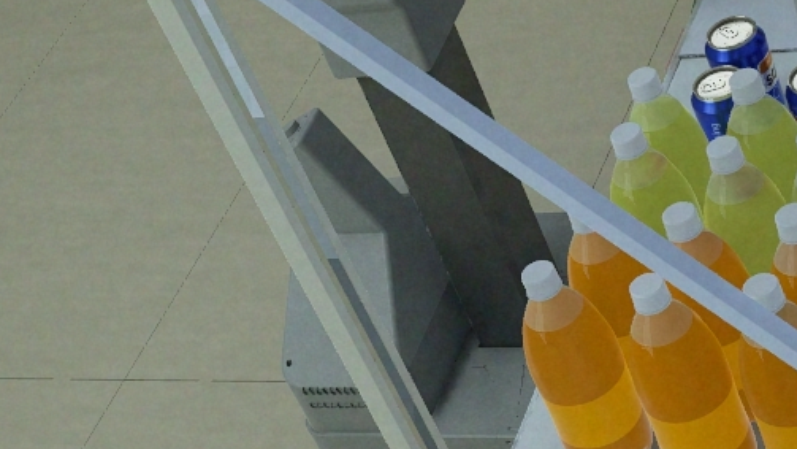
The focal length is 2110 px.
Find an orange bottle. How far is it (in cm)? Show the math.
Location: (582, 343)
Edges: (535, 386), (622, 351)
Size in the image = sqrt((622 - 535)^2 + (386 - 351)^2) = 94 px
Real size: about 8.4 cm
Distance = focal length * real size / size in the image = 2110 * 8.4 / 94 = 188.6 cm
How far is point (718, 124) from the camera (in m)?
2.163
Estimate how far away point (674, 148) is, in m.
2.024
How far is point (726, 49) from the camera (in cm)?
221.2
